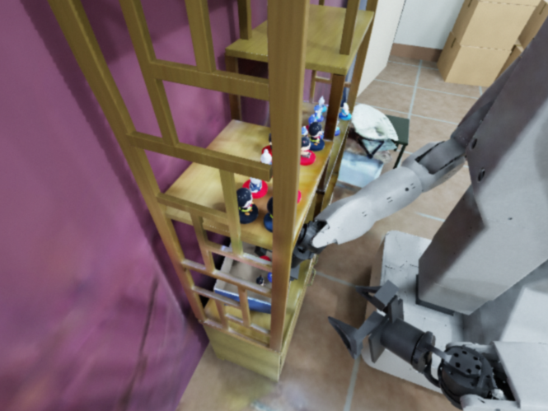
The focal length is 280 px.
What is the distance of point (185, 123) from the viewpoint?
553mm

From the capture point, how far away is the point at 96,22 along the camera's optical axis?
340mm

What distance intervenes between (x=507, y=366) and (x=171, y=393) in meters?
0.860

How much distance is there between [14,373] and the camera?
0.352 metres

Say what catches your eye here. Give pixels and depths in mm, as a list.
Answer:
- big headed figurine (315, 125): 554 mm

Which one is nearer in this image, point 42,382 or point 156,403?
point 42,382

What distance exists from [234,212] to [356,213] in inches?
15.37

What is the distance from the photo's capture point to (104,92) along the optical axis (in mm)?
318

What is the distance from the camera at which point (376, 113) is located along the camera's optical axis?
5.394 feet

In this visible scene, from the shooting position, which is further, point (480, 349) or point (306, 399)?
point (306, 399)

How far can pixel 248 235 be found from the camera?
435mm

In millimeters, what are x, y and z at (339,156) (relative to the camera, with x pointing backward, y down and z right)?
(-1161, -208, 272)

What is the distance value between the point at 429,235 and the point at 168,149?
58.86 inches

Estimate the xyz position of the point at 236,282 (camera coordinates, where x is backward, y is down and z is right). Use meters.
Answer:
(-0.543, 0.146, -0.072)

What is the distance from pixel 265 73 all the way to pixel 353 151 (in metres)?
1.012

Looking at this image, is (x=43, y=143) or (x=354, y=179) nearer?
(x=43, y=143)

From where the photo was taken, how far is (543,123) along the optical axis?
44.3cm

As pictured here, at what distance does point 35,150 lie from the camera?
12.48 inches
